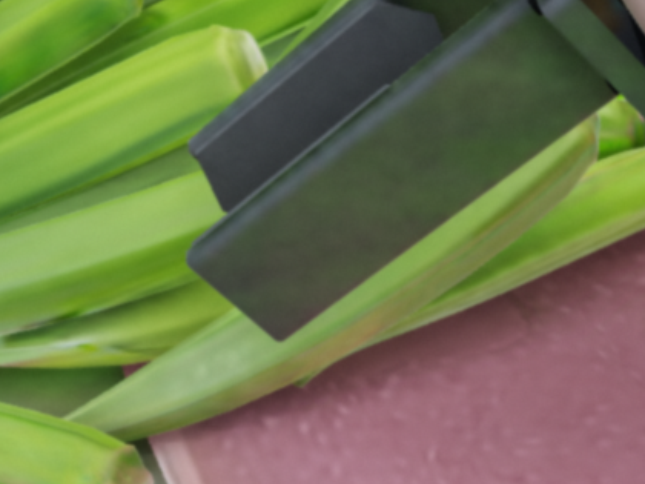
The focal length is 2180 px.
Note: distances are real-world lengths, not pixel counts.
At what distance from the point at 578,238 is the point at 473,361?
0.045m

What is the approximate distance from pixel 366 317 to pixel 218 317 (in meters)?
0.035

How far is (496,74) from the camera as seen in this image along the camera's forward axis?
377 mm

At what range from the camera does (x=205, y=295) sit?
51.0cm

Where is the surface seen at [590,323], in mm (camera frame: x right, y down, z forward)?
(66, 20, 540)

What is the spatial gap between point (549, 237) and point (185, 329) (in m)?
0.097

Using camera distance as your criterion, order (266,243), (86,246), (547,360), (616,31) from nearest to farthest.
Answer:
(616,31)
(266,243)
(86,246)
(547,360)

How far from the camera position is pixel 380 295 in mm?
501

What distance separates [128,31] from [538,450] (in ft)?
0.483

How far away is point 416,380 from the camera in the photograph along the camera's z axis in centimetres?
51.8

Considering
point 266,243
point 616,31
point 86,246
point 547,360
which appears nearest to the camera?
point 616,31

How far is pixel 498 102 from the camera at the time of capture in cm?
38.0

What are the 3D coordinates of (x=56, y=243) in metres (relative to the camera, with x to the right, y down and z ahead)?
(-0.060, 0.000, 0.492)

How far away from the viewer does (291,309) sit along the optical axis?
0.406 m

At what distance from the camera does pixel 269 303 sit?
1.329ft

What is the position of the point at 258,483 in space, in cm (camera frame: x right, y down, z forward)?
(-1.4, 5.4, 48.7)

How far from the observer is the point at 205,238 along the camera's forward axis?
40.0 cm

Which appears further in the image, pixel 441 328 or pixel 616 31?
pixel 441 328

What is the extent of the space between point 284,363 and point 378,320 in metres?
0.026

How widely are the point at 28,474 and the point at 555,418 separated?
4.96 inches

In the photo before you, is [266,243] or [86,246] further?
[86,246]

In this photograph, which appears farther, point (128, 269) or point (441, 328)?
point (441, 328)

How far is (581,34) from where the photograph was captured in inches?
13.83
